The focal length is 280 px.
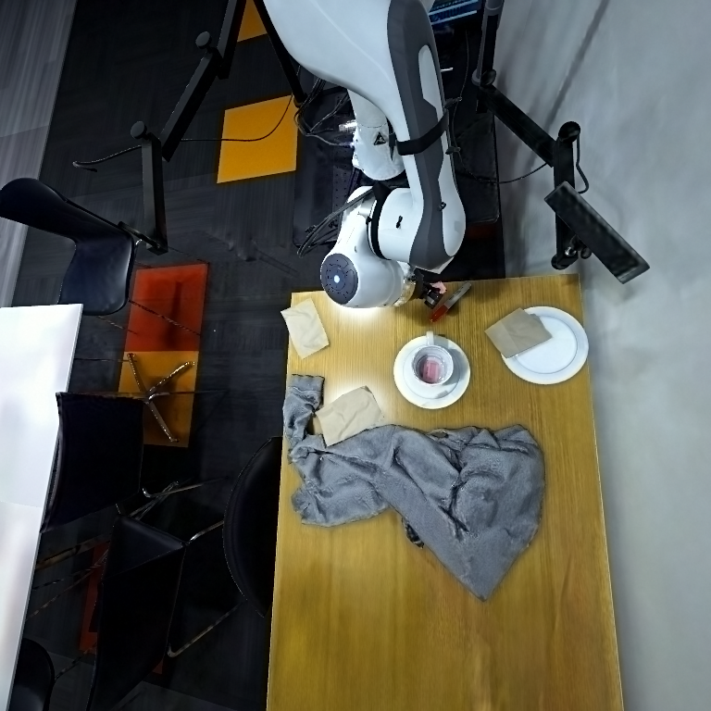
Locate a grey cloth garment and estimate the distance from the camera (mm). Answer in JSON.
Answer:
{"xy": [475, 482], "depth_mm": 573}

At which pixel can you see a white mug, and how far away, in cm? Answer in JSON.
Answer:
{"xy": [445, 361], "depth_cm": 66.6}

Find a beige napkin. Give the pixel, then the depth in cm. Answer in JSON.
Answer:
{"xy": [308, 340], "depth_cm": 81.3}

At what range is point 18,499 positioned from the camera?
1.037m

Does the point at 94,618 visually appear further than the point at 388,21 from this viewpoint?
Yes

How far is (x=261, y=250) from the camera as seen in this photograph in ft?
6.060

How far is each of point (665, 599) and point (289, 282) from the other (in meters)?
1.824

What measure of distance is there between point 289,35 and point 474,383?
670 mm

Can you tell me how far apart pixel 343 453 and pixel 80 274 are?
184.0cm

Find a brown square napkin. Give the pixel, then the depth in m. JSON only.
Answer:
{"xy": [527, 331], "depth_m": 0.673}

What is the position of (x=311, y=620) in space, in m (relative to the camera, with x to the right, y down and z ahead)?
(-0.109, 0.659, 0.698)

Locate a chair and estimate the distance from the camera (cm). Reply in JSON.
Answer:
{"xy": [110, 259], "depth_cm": 155.5}

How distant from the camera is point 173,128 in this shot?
1.907ft

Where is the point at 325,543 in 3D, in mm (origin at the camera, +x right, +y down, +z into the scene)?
(-77, 482, 718)

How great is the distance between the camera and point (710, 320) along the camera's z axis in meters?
0.412

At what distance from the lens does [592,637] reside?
0.571m

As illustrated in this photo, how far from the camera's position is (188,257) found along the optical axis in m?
1.974

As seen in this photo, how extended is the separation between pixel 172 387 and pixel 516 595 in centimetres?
199.8

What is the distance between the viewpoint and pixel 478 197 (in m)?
0.756

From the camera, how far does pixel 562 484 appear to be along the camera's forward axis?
62.2 cm

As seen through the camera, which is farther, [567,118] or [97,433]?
[97,433]

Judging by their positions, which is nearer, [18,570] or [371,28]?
[371,28]
